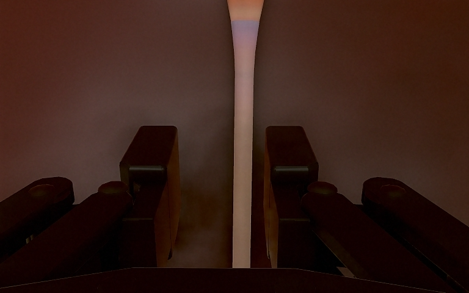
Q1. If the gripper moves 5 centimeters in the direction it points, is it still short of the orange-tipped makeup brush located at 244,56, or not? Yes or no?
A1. No

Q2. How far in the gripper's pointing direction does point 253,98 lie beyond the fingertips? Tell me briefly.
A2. Looking down the gripper's axis, the fingertips are behind point 253,98 by 2.8 centimeters.

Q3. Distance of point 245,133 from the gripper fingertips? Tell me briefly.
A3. The distance separating point 245,133 from the fingertips is 2.3 centimeters.

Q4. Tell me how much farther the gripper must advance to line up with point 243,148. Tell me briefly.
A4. The remaining forward travel before the fingers are even with point 243,148 is 2.1 centimeters.

